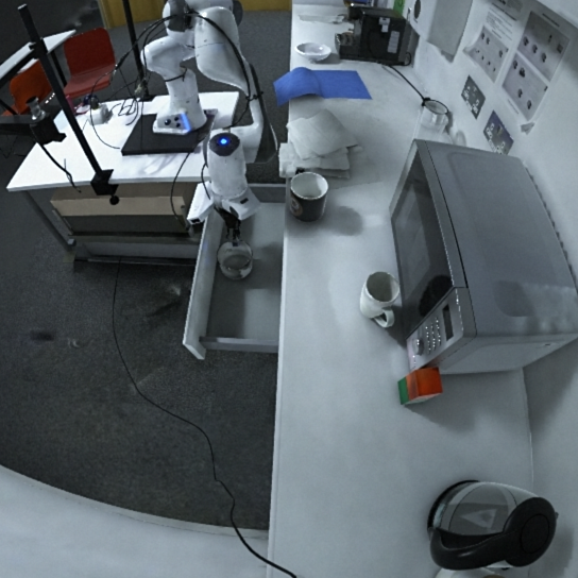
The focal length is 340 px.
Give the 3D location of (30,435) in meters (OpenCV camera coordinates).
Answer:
(-1.337, 0.787, 1.321)

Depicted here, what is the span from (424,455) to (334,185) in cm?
70.6

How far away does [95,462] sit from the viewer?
1306mm

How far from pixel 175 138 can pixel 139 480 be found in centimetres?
148.0

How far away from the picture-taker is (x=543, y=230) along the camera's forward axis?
544 millimetres

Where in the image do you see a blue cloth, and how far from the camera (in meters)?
(317, 84), 1.154 meters

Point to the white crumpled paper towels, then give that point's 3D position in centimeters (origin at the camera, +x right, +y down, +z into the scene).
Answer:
(322, 141), at (10.5, -44.5, 97.2)

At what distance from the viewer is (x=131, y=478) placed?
1292mm

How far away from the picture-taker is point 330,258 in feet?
2.621

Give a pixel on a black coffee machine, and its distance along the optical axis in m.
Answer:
(377, 32), 1.160 m

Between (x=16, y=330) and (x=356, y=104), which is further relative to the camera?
(x=16, y=330)

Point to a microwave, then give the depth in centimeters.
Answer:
(473,288), 48.1 centimeters

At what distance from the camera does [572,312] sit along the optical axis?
18.22 inches

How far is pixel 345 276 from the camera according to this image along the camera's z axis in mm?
777

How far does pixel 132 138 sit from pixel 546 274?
1.412m

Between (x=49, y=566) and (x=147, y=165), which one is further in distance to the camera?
(x=147, y=165)

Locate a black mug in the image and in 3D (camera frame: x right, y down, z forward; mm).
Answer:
[312,185], at (62, -261, 839)

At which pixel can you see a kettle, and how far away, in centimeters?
[492,514], 37.9 centimeters

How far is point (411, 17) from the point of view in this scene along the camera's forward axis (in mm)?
927

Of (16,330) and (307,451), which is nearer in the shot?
(307,451)

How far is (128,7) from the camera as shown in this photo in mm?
971

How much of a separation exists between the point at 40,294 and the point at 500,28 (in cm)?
246.8

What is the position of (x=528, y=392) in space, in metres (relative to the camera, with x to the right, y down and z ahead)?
(0.556, 0.244, 0.638)
